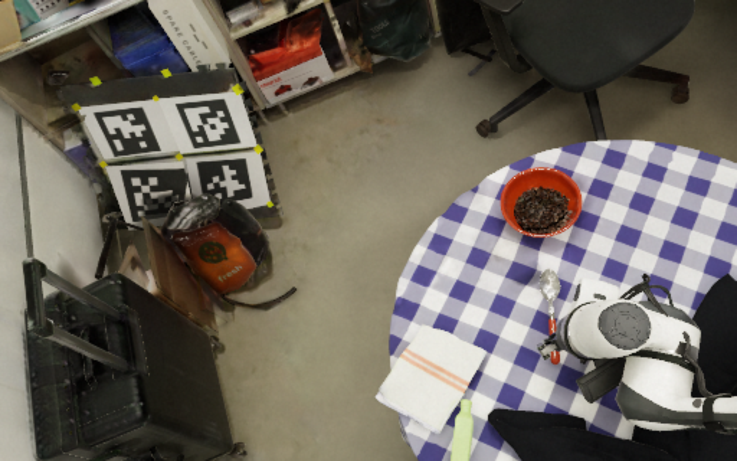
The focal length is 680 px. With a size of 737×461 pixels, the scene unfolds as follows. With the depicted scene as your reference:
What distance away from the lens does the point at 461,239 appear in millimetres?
1474

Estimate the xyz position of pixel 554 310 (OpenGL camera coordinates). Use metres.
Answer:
(0.373, -0.160, -1.362)

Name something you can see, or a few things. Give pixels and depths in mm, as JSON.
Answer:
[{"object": "desk chair", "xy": [573, 54], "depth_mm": 1943}, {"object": "dark brown chunks", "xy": [550, 198], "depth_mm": 1452}, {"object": "shopping bag", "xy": [223, 249], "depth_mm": 2127}, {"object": "white towel", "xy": [445, 376], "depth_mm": 1329}, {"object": "red handled spoon", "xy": [549, 275], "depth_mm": 1379}, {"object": "black suitcase", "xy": [163, 392], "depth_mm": 1718}]

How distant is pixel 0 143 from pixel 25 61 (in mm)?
457

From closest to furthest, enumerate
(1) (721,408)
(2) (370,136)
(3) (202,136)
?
1. (1) (721,408)
2. (3) (202,136)
3. (2) (370,136)

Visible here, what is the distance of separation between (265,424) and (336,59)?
4.464ft

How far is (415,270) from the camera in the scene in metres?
1.468

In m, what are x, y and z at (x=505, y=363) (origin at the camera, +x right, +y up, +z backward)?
(0.270, -0.261, -1.337)

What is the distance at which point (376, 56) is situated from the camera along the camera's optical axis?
8.441ft

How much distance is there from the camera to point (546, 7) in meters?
2.034

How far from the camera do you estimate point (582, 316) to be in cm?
104.0

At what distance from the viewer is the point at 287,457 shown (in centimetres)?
209.0

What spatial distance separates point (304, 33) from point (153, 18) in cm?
52.1

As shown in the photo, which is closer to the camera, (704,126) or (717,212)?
(717,212)

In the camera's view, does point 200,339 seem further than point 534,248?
Yes

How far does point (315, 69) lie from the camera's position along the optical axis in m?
2.537

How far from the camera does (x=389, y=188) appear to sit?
7.961 ft

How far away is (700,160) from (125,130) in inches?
69.32
